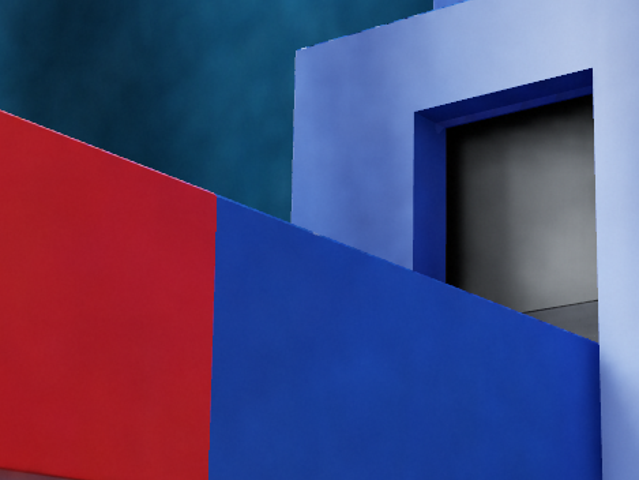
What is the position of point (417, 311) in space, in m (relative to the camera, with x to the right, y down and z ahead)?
(0.008, 0.005, 0.113)

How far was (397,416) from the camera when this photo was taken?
10.9cm

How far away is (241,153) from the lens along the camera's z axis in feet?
0.697

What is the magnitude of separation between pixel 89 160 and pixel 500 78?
0.226 feet

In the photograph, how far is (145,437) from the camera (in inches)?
3.46

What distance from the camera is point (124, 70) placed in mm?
233

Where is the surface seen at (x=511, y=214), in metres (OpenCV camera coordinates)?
(0.021, -0.003, 0.160)

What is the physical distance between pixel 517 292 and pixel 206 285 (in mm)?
68

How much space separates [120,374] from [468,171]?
0.084 metres

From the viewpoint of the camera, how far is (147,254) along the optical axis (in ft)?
0.298

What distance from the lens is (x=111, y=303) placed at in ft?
0.288

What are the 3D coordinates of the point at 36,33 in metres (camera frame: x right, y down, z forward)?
(-0.047, -0.034, 0.249)

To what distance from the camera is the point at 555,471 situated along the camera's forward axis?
0.126 m

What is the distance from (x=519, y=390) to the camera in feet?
0.404

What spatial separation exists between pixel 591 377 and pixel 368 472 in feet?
0.120

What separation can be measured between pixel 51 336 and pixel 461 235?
0.281 feet

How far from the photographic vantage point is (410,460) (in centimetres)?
10.9

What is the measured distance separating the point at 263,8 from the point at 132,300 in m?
0.132
